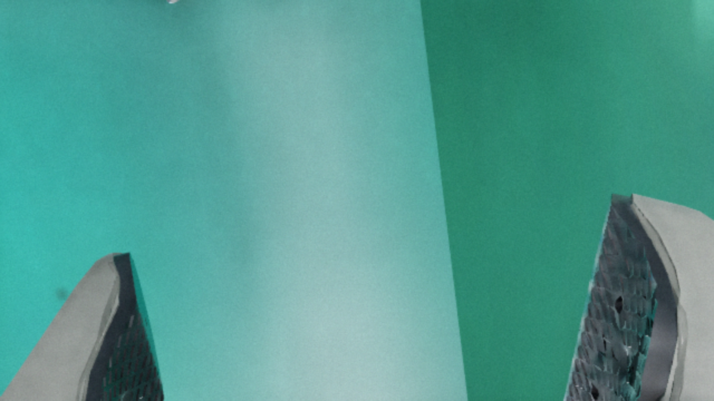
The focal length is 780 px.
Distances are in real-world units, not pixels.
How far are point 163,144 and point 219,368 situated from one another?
0.067 metres

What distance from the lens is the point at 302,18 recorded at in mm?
212

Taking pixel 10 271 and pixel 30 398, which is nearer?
pixel 30 398

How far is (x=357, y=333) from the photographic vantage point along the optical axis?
22.7 cm

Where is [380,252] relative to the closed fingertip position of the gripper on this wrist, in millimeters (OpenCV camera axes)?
(6, 6, 91)

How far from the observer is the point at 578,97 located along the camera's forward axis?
214mm

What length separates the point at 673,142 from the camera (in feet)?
0.706

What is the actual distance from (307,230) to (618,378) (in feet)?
0.434

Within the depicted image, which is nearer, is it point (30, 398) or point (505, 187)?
point (30, 398)

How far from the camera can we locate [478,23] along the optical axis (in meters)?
0.211

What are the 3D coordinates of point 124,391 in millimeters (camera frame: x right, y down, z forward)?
(-32, 27, 109)

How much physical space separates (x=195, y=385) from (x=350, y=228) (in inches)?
2.61

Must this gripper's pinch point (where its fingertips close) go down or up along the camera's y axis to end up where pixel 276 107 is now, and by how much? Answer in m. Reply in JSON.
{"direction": "up", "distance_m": 0.035}

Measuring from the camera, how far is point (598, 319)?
4.13 inches

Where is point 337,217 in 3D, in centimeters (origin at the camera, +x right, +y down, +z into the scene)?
(-0.6, 0.5, 22.1)

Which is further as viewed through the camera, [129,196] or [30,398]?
[129,196]

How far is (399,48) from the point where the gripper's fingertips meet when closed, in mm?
96

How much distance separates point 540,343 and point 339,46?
102 mm

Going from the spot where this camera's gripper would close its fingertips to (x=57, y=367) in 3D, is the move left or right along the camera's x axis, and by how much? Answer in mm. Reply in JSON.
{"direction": "left", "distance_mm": 40}

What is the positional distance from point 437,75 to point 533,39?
0.090 ft

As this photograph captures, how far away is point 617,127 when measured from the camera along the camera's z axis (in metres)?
0.215

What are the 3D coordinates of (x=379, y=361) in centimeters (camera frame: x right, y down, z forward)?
(0.7, 4.7, 22.8)

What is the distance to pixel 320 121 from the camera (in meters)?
0.217

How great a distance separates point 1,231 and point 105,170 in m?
0.036

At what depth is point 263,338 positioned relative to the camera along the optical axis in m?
0.228
